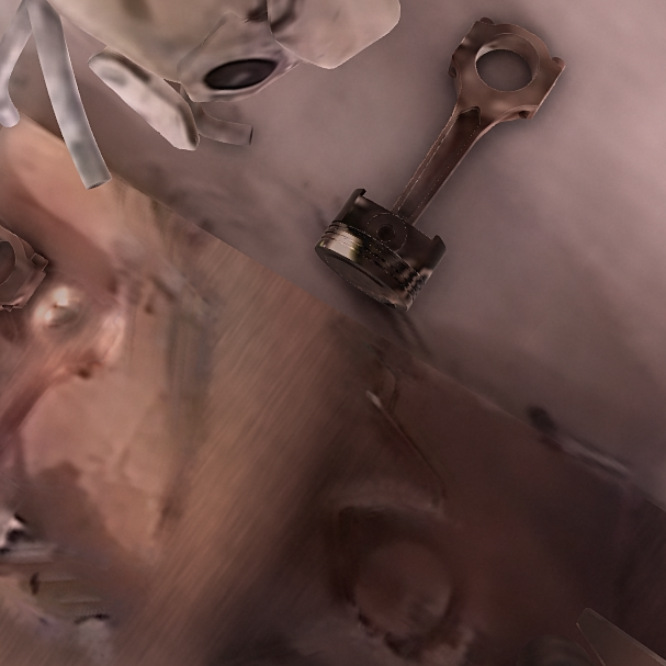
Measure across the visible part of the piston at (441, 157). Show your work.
Real span ≈ 20.0 cm
Edge pixels: (355, 287), (526, 30)
Span in the image = √((526 − 355)² + (287 − 30)²) = 309 px
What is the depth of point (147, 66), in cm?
38.8
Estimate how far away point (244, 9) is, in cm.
35.9
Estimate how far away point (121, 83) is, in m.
0.453
